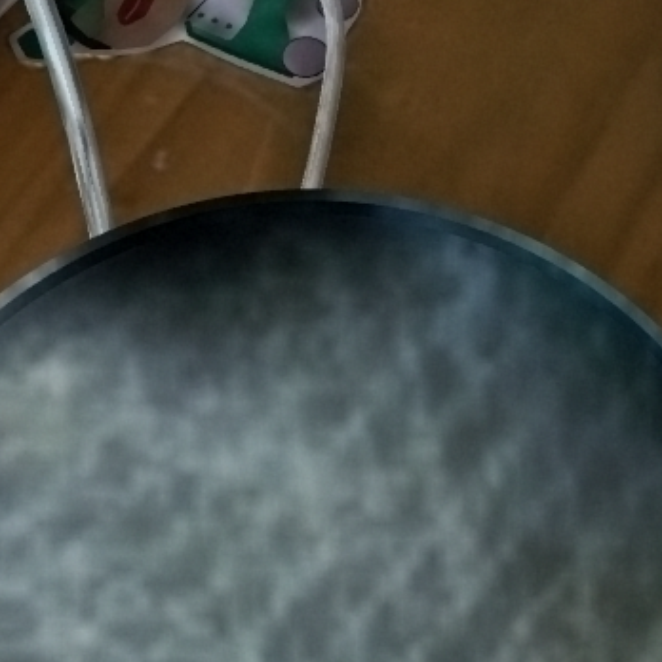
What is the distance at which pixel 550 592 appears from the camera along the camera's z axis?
14.4 centimetres

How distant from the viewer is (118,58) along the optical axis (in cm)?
33.0

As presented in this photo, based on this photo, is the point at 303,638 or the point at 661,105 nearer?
the point at 303,638

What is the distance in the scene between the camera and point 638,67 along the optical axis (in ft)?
1.069

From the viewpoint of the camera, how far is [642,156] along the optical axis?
31.8cm

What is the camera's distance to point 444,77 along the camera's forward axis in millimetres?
326

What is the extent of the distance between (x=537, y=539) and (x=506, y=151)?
18.2cm

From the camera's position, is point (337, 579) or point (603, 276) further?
point (603, 276)

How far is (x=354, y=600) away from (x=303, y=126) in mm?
189

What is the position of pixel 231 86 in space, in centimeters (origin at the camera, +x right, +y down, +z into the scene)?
(-1.9, -4.6, 32.7)

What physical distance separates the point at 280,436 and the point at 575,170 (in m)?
0.179

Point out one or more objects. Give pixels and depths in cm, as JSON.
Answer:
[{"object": "white cable", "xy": [88, 156], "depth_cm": 21.8}]

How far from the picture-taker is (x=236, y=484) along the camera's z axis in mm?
148

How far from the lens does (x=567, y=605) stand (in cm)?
14.3

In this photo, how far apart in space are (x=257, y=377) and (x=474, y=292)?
0.021m

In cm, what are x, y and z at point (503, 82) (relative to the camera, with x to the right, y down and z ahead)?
(3.2, -4.6, 32.5)

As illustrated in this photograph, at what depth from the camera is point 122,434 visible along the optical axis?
0.150m
